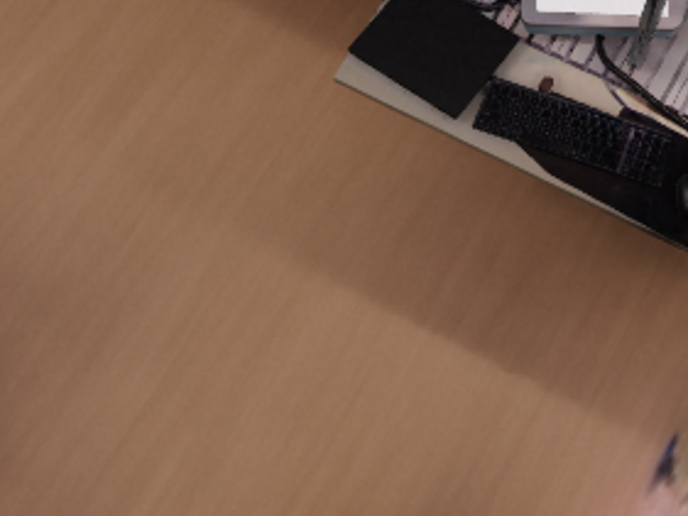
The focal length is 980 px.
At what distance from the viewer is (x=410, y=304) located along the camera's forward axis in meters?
2.486

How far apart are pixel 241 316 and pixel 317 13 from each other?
89.8cm

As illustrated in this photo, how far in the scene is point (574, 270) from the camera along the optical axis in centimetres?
246.0

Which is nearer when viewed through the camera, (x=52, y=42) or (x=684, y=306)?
(x=684, y=306)

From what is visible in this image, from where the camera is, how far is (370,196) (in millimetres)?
2606

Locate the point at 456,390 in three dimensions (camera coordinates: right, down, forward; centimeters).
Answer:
(27.5, 32.5, 239.1)

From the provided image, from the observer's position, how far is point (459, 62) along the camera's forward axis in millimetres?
1831

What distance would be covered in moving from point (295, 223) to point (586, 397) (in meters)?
0.873

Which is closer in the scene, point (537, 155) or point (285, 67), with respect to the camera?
point (537, 155)

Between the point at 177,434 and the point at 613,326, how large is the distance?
1.098 meters

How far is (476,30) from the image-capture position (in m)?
1.851

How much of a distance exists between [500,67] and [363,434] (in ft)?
3.242

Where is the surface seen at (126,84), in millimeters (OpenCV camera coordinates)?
(-575, -466, 2817)

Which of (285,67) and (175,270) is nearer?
(175,270)

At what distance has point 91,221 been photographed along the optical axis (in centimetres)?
268.3

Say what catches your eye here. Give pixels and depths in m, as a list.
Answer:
- black keyboard [615,147]: 1.729 m
- black flat panel [419,42]: 1.856 m

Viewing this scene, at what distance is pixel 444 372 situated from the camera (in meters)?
2.411

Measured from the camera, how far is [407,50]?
185.4 cm
